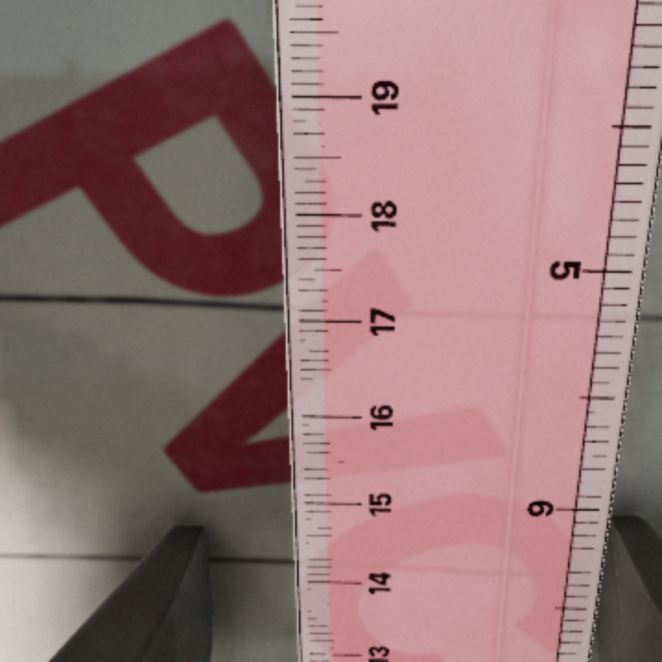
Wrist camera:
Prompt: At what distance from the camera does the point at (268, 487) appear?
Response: ~4.3 in

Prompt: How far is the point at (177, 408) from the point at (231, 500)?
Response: ~0.5 in

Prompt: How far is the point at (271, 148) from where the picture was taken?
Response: ~3.5 in

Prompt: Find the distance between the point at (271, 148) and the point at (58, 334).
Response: ~1.0 in

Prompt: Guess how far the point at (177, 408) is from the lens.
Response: ~4.1 in

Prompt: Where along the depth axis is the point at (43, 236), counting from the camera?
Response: ~3.8 in

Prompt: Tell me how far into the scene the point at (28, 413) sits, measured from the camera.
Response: ~4.2 in

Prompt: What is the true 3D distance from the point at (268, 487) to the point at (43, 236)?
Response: ~1.3 in

